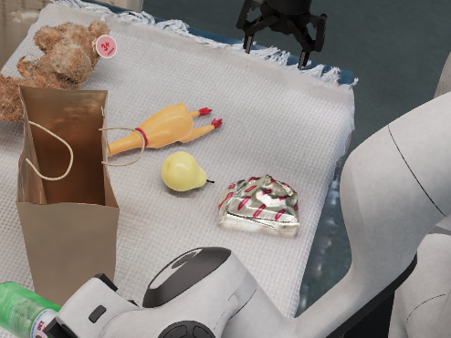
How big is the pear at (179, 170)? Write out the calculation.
Real size ≈ 7.5 cm
Edge pixels: (168, 157), (194, 187)
Apparent size = √((194 - 168)² + (187 - 157)²) = 40 px
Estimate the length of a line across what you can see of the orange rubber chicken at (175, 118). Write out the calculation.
Real size ≈ 8.1 cm
Edge pixels: (169, 105), (186, 142)
Apparent size = √((186 - 169)² + (142 - 105)²) = 41 px
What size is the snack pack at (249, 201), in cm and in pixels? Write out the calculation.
Real size ≈ 15.1 cm
Edge pixels: (220, 197), (298, 210)
Apparent size = √((298 - 220)² + (210 - 197)²) = 79 px
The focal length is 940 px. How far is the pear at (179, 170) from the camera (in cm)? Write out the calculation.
Distance from the camera = focal length · real size / apparent size = 940 · 7.5 / 40 = 176.2 cm
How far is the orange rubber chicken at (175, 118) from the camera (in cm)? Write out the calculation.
Distance from the camera = focal length · real size / apparent size = 940 · 8.1 / 41 = 185.7 cm
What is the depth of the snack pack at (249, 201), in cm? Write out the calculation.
Distance from the camera = focal length · real size / apparent size = 940 · 15.1 / 79 = 179.7 cm
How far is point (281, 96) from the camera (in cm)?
204.2
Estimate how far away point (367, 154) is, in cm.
91.7
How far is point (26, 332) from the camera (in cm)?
123.0
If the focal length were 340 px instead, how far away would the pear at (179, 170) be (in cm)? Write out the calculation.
Distance from the camera = focal length · real size / apparent size = 340 · 7.5 / 40 = 63.8 cm
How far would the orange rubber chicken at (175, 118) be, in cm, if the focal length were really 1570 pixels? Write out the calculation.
Distance from the camera = focal length · real size / apparent size = 1570 · 8.1 / 41 = 310.2 cm
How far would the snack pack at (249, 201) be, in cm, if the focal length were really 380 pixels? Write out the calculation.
Distance from the camera = focal length · real size / apparent size = 380 · 15.1 / 79 = 72.6 cm
